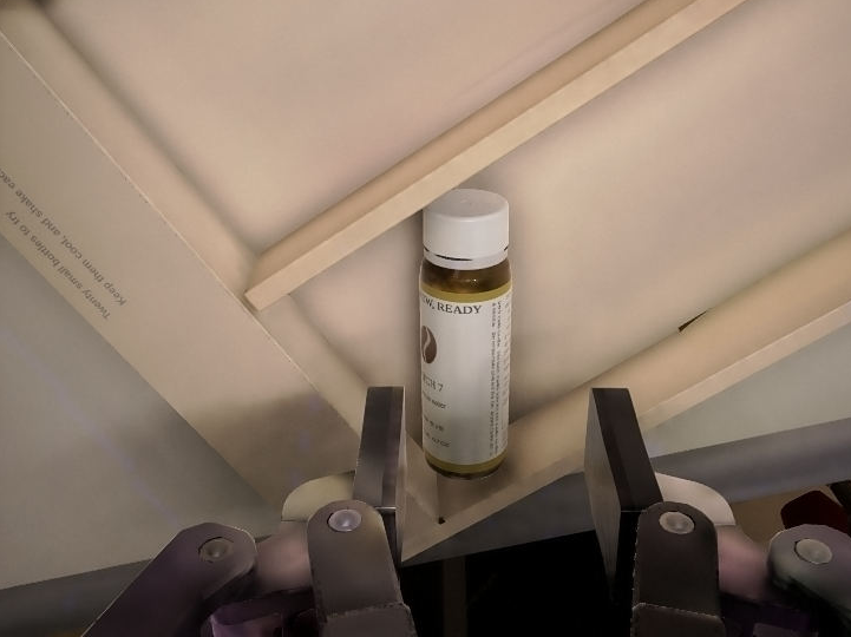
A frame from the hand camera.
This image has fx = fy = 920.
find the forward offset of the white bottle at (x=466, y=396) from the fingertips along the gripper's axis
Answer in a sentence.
The axial distance from the jaws to the white bottle at (x=466, y=396) is 5 centimeters.
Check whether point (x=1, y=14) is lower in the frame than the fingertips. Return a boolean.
False.
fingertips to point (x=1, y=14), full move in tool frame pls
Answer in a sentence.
I can touch point (x=1, y=14) with my fingertips by moving 11 centimeters to the left, 7 centimeters up and 5 centimeters forward.
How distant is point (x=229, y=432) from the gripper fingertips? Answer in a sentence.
Distance from the claw tips to point (x=229, y=432) is estimated at 9 centimeters.
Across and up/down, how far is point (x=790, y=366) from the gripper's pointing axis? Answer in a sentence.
The in-plane displacement from the gripper axis to point (x=790, y=366) amounts to 9 centimeters to the right and 3 centimeters down.
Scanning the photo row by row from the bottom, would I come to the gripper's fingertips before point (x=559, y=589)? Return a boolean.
False.
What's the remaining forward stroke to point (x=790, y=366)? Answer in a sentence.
The forward offset of point (x=790, y=366) from the gripper's fingertips along the gripper's axis is 8 centimeters.
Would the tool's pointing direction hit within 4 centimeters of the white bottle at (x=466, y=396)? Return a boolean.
True
